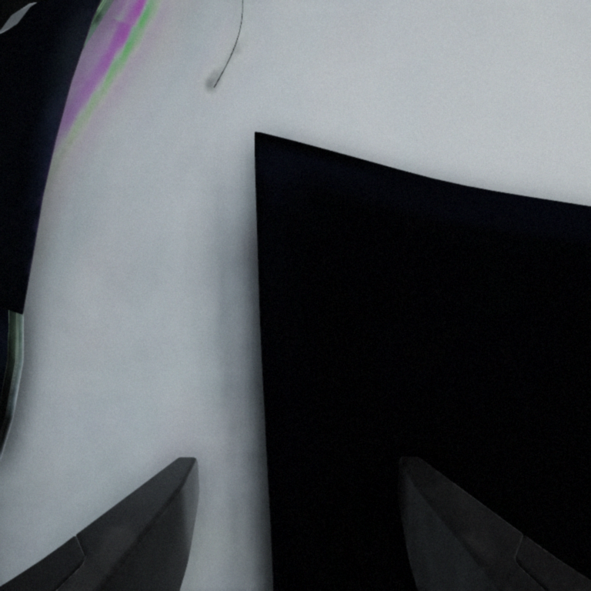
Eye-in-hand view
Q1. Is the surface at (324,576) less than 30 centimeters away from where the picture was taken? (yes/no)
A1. Yes

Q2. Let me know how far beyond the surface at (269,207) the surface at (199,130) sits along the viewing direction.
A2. ~2.2 centimeters

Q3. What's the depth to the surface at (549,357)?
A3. ~14.7 centimeters

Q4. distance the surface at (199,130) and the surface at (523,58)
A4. ~11.8 centimeters

